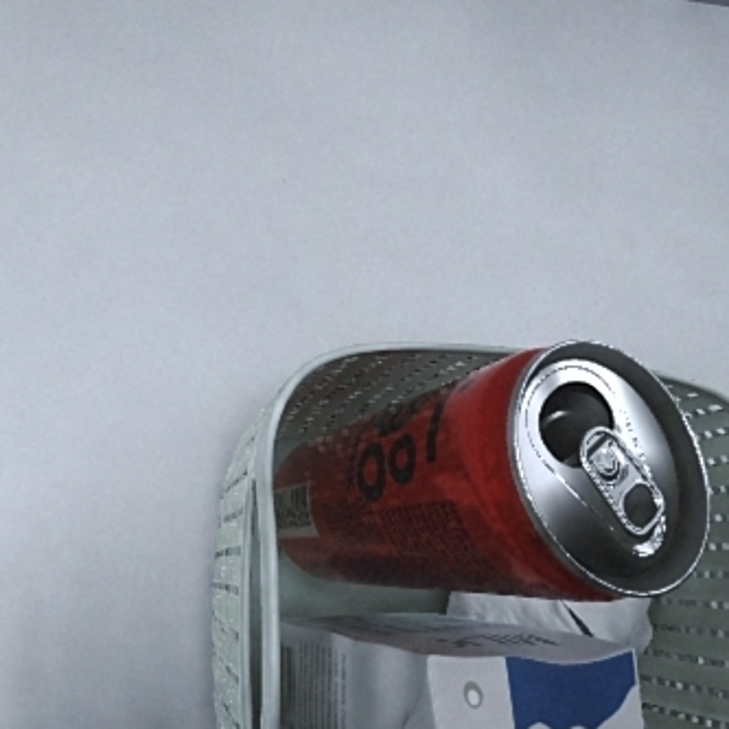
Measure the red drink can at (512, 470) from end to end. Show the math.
Real span ≈ 13.6 cm
Edges: (276, 470), (706, 470)
Span in the image = 706 - 276 = 430 px
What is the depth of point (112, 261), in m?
0.267
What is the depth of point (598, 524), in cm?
12.7
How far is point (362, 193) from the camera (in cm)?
33.2
